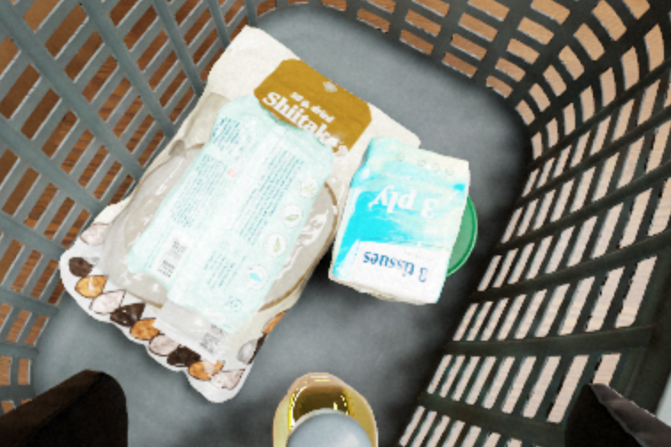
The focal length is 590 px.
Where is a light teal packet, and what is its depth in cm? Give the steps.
Location: (238, 196)
Endpoints: (178, 302), (292, 125)
Size in pixels = √((292 - 178)² + (302 - 125)²) = 211 px
Real size ≈ 12.5 cm
Distance from the camera = focal length × real size / size in pixels = 590 × 12.5 / 211 = 35.0 cm
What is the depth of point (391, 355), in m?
0.371
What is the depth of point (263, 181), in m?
0.342
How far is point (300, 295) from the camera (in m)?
0.379
